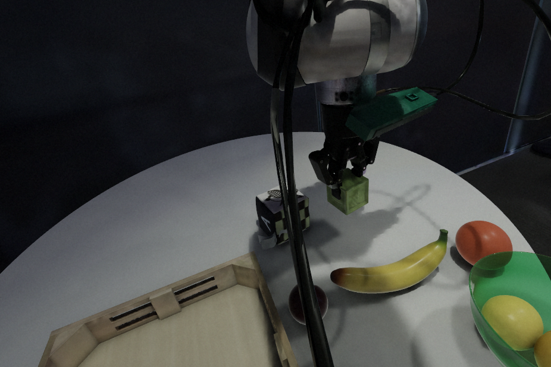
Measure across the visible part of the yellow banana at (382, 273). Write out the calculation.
Actual size ≈ 15.9 cm
Endpoints: (345, 288), (446, 249)
Apparent size = √((446 − 345)² + (288 − 249)²) = 108 px
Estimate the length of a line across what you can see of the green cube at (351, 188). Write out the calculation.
Actual size ≈ 7.8 cm
Endpoints: (333, 205), (365, 177)
Apparent size = √((365 − 333)² + (205 − 177)²) = 43 px
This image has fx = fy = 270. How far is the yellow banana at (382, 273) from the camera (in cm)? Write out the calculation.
Depth = focal length × actual size ÷ apparent size = 270 × 15.9 ÷ 108 = 39.8 cm
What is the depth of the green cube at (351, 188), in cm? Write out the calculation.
Depth = focal length × actual size ÷ apparent size = 270 × 7.8 ÷ 43 = 49.0 cm
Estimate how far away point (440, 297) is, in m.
0.386
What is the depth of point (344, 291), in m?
0.412
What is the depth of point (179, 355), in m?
0.354
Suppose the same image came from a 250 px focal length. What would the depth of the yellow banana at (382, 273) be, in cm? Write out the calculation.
Depth = focal length × actual size ÷ apparent size = 250 × 15.9 ÷ 108 = 36.8 cm
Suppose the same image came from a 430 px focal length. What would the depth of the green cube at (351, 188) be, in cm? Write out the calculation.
Depth = focal length × actual size ÷ apparent size = 430 × 7.8 ÷ 43 = 78.0 cm
